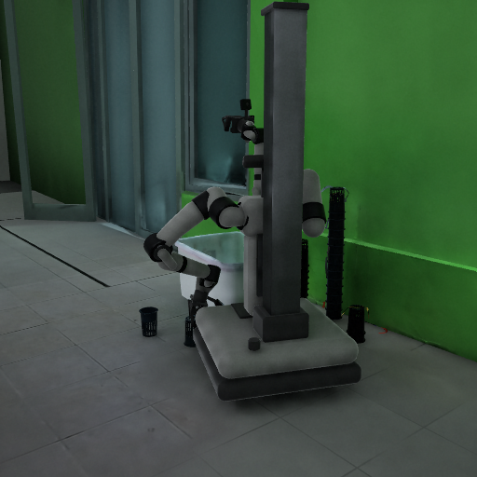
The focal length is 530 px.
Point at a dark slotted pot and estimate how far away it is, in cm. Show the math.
Location: (150, 317)
Endpoints: (148, 306), (148, 337)
Apparent span = 337 - 306 = 31 px
True span ≈ 13.0 cm
Depth = focal length · true span / apparent span = 530 · 13.0 / 31 = 222.3 cm
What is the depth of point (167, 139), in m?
3.652
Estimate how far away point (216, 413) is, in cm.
167.4
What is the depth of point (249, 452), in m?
1.480
